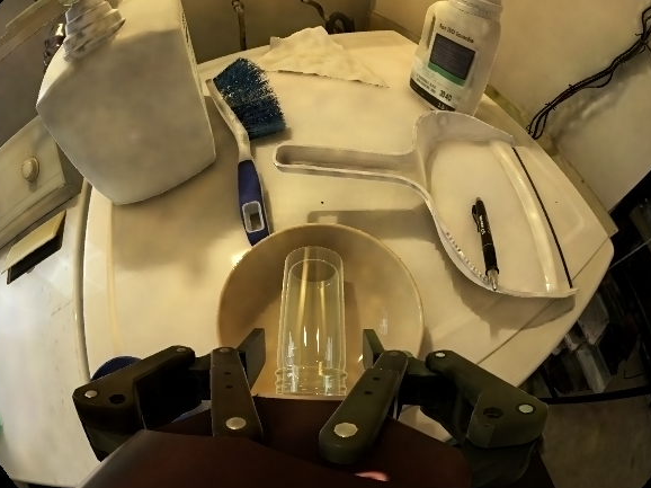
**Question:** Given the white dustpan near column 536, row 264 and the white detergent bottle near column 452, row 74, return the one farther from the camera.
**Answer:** The white detergent bottle

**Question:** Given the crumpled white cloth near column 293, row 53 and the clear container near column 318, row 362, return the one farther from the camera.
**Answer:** The crumpled white cloth

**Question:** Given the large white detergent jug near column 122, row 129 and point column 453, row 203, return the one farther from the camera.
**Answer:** Point column 453, row 203

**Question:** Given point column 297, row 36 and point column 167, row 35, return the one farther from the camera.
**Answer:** Point column 297, row 36

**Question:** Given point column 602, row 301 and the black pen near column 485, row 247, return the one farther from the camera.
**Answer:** Point column 602, row 301

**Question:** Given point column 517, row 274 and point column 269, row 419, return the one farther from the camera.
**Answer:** Point column 517, row 274

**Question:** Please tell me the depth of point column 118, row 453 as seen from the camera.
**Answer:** Around 0.021 m

